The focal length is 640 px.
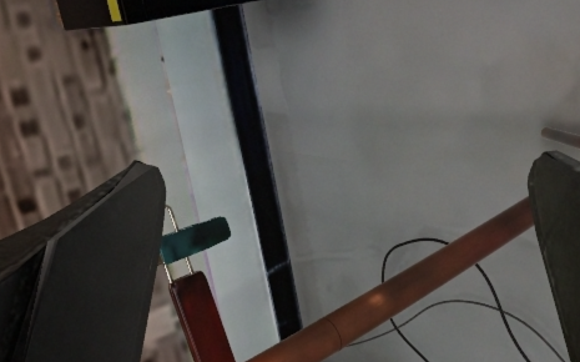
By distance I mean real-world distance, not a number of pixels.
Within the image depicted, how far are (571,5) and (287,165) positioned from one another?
3.166ft

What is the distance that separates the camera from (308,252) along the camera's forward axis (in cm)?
187.8

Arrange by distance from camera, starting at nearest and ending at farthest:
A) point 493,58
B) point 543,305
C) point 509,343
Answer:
point 493,58
point 543,305
point 509,343

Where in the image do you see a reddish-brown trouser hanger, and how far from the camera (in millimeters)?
(192,313), 477 millimeters

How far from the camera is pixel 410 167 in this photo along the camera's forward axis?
1.421m

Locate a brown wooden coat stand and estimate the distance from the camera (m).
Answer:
(296, 351), 0.532 m

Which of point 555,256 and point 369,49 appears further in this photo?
point 369,49

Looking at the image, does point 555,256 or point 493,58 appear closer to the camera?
point 555,256

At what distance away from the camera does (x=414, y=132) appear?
1377 millimetres

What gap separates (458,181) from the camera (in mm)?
1321

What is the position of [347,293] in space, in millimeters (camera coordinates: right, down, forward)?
(161, 315, 1785)

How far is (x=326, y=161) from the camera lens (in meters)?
1.667

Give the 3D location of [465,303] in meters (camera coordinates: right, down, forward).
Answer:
(0.395, 0.275, 1.420)

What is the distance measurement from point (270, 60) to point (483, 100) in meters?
0.692

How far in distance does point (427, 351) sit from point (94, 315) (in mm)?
1571

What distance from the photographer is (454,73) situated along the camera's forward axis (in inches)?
48.73

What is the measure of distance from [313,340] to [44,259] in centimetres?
46.4

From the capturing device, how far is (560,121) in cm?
108.7

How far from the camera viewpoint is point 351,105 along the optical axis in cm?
151.6
